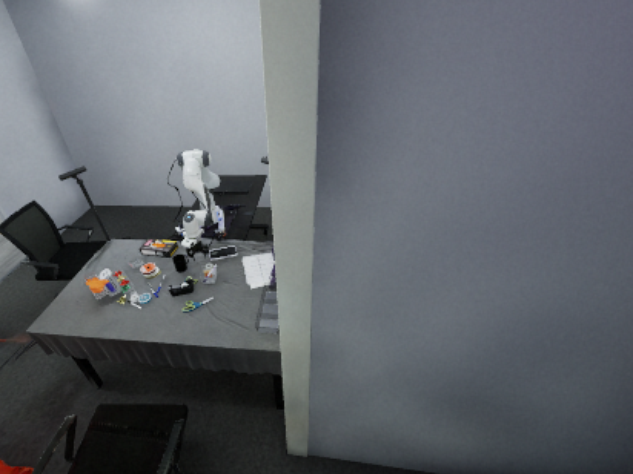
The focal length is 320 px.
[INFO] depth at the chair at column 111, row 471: 133 centimeters
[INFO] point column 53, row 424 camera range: 185 centimeters
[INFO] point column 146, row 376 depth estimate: 218 centimeters
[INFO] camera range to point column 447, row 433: 162 centimeters
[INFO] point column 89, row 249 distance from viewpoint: 264 centimeters
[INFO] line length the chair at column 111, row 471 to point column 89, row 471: 10 centimeters
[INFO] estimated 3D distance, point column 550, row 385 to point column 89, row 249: 324 centimeters
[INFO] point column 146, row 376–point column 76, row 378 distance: 54 centimeters
